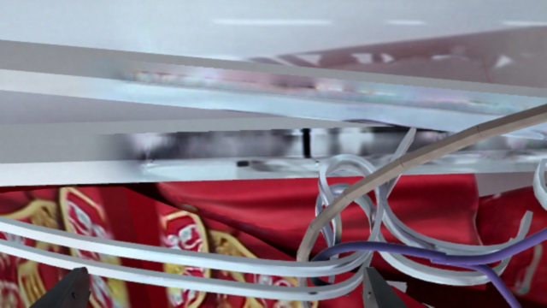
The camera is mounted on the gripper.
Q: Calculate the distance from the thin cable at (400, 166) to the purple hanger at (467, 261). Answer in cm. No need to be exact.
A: Best guess: 7 cm.
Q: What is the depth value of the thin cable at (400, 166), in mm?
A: Roughly 285 mm.
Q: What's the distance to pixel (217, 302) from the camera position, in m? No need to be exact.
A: 0.73 m.
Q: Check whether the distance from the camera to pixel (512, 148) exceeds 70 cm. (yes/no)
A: No
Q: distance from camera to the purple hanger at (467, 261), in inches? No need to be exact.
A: It's about 12 in away.
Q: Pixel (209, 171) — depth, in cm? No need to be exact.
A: Close to 39 cm.
